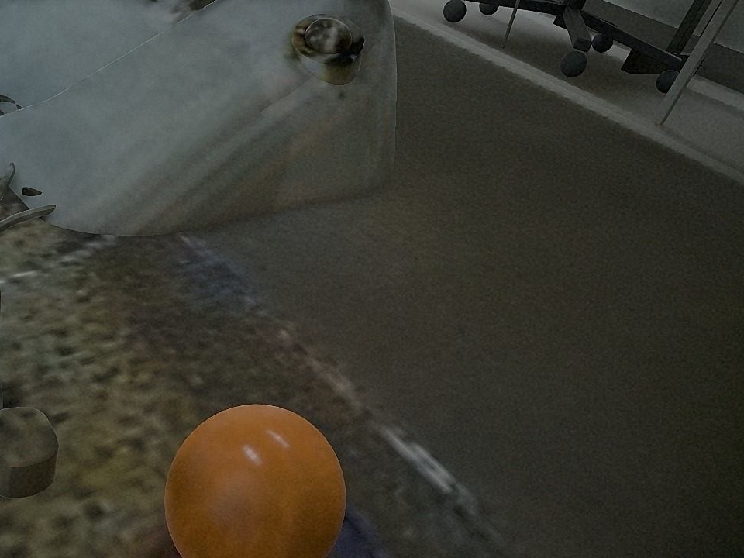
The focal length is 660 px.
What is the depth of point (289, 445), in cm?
26.7
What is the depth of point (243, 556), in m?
0.25
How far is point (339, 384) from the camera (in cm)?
42.5
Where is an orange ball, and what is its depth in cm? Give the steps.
Pixel: (232, 468)
Edge pixels: (166, 481), (343, 481)
Size in pixels = 343 - 166 = 177 px
Physical size ≈ 7.3 cm
Depth = focal length · physical size / size in pixels = 660 · 7.3 / 177 = 27.2 cm
